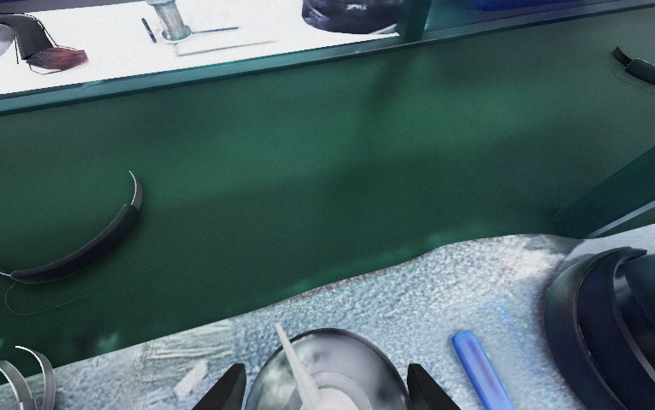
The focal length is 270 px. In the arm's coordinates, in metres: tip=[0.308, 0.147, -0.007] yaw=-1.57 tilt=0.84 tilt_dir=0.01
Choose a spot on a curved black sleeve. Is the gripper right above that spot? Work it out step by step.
Curved black sleeve: at (107, 239)
Spot straight below the gripper: (326, 373)
Error right in the picture ≈ -0.254 m
Error up in the picture ≈ 0.129 m
Picture right, in the arm's axes = (cos(yaw), sin(yaw)) = (cos(-1.57), sin(-1.57)) = (0.001, -1.000)
Picture up, in the arm's axes = (-sin(yaw), cos(yaw)) = (1.000, 0.001)
Move = error right × picture right + error up × picture up = -0.254 × (0.001, -1.000) + 0.129 × (1.000, 0.001) = (0.129, 0.254) m
New position = tip + move = (0.308, 0.147) + (0.129, 0.254) = (0.437, 0.401) m
Distance to move = √(0.129² + 0.254²) = 0.285 m
Lined up (within 0.02 m)? 0.285 ≥ 0.02, so no
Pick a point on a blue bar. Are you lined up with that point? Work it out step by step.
Blue bar: at (478, 377)
Spot straight below the gripper: (326, 373)
Error right in the picture ≈ 0.132 m
Error up in the picture ≈ -0.004 m
Picture right, in the arm's axes = (cos(yaw), sin(yaw)) = (cos(-1.57), sin(-1.57)) = (0.001, -1.000)
Picture up, in the arm's axes = (-sin(yaw), cos(yaw)) = (1.000, 0.001)
Move = error right × picture right + error up × picture up = 0.132 × (0.001, -1.000) + (-0.004) × (1.000, 0.001) = (-0.004, -0.132) m
New position = tip + move = (0.308, 0.147) + (-0.004, -0.132) = (0.304, 0.015) m
Distance to move = √((-0.004)² + (-0.132)²) = 0.132 m
Lined up (within 0.02 m)? 0.132 ≥ 0.02, so no
